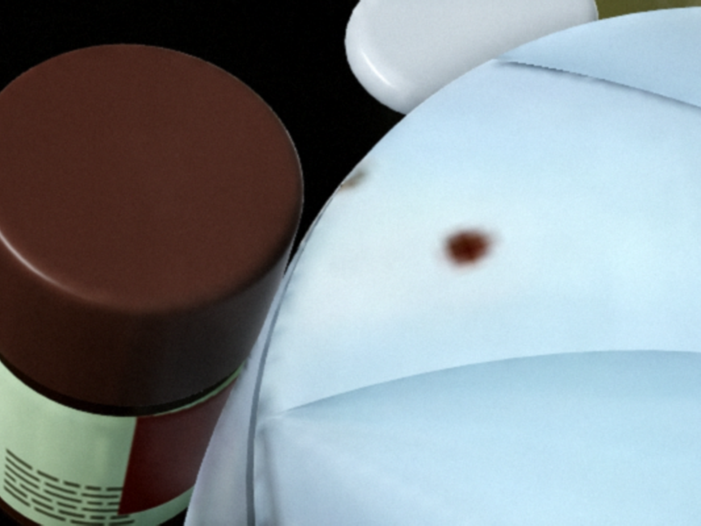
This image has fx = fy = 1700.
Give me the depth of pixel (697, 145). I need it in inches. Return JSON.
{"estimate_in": 9.8}

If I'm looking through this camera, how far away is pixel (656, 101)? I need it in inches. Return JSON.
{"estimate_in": 10.3}

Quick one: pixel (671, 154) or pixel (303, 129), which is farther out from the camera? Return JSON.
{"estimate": "pixel (303, 129)"}

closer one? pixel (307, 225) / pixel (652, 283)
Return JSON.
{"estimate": "pixel (652, 283)"}

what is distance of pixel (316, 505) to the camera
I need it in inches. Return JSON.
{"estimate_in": 9.4}

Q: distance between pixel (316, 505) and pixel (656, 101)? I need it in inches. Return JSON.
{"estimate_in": 3.2}

